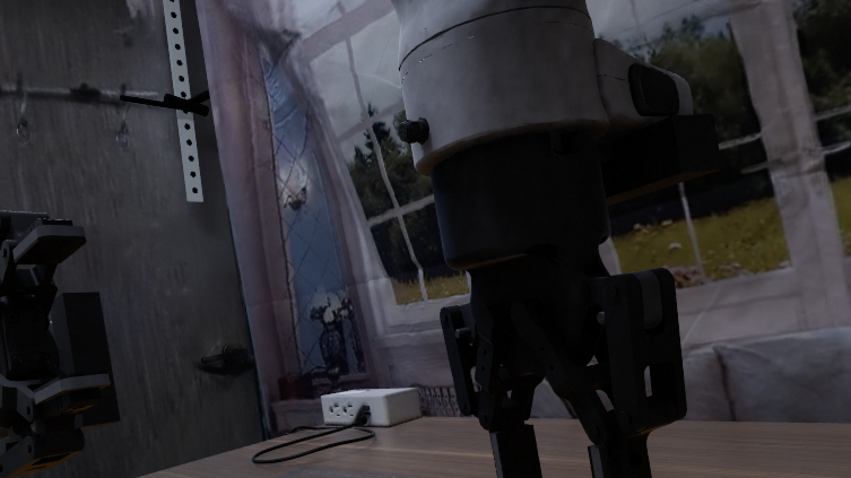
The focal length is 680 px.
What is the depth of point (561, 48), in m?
0.27
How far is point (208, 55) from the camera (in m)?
1.21
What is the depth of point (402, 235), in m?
0.92
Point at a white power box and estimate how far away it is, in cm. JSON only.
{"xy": [404, 406], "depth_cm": 95.1}
